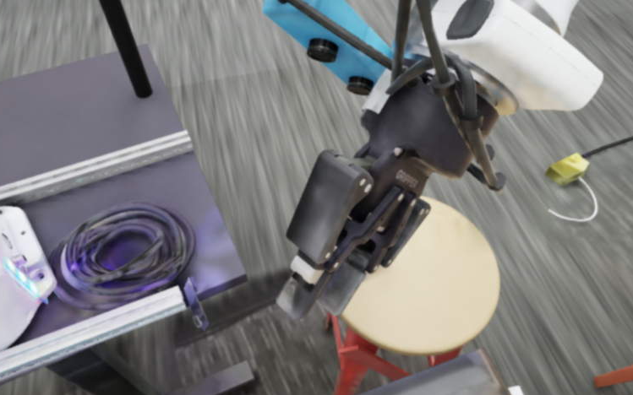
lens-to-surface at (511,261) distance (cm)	165.1
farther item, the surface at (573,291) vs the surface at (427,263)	surface at (573,291)
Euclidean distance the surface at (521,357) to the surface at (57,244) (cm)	137.9
